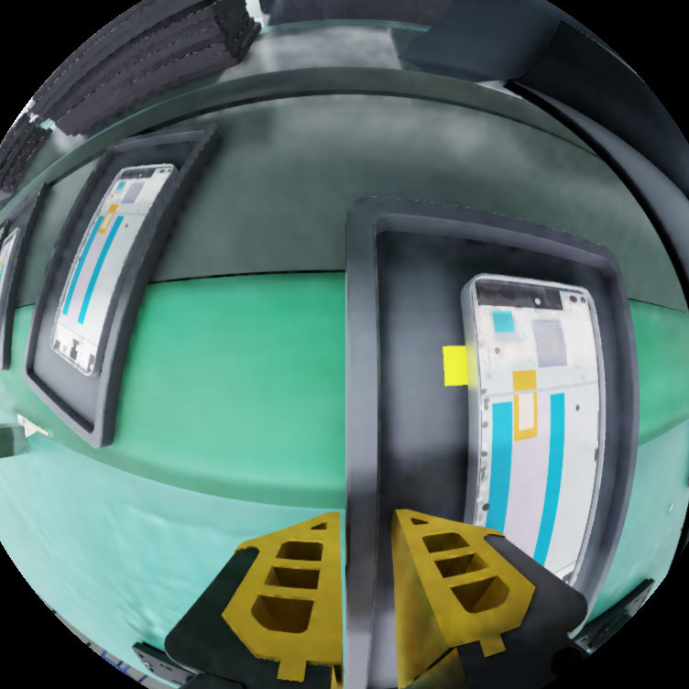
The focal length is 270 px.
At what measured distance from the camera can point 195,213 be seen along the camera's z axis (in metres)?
0.15

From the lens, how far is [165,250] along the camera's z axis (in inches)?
5.79

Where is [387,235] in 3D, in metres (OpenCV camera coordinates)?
(0.017, -0.043, 0.100)

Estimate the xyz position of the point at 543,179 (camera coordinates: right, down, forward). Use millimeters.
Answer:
(161, -133, 151)

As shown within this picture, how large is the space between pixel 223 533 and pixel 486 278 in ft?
0.63

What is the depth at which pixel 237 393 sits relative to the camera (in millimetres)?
136

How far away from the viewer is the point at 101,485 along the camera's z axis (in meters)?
0.13

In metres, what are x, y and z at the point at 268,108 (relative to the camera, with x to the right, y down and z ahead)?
(-0.063, -0.195, 0.161)

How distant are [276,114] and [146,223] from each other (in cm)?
13.0

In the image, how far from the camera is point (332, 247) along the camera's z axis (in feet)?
0.47

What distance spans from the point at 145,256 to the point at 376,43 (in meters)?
0.34

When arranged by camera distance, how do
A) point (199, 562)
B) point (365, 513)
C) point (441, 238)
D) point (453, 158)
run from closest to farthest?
point (365, 513) → point (441, 238) → point (199, 562) → point (453, 158)

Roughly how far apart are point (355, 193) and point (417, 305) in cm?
9.5

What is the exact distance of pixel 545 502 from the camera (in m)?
0.08

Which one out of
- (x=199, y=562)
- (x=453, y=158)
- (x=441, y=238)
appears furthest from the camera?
(x=453, y=158)

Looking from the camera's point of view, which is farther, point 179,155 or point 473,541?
point 179,155

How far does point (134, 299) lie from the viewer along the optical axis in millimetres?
134

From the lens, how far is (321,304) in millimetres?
141

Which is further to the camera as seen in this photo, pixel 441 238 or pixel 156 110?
pixel 156 110

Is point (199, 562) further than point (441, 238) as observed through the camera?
Yes

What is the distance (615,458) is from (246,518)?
211mm

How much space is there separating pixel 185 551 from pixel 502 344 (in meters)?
0.22

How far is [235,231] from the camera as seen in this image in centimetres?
14.7
